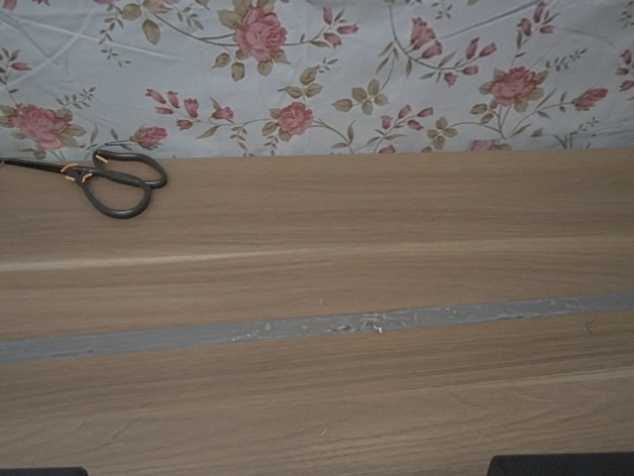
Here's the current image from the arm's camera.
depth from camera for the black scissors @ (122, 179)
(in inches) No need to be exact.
about 23 in

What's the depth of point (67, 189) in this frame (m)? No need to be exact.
about 0.58 m

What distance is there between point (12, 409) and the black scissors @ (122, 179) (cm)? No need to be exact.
about 28 cm

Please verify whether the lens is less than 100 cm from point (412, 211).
yes

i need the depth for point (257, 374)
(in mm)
about 443 mm

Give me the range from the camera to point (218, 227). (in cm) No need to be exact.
about 56 cm

